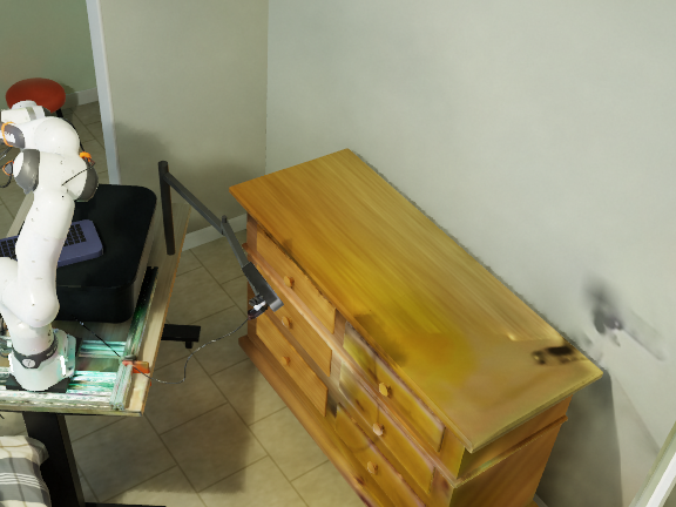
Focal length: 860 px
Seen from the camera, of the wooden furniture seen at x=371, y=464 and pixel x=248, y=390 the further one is pixel x=248, y=390.
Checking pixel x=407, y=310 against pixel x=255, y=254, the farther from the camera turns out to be pixel x=255, y=254.
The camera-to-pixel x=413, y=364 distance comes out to 2.6 meters.
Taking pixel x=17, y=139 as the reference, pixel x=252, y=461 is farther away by 0.9 meters.
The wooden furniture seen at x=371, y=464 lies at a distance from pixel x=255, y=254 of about 0.9 meters.
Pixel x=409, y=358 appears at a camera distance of 2.6 meters.
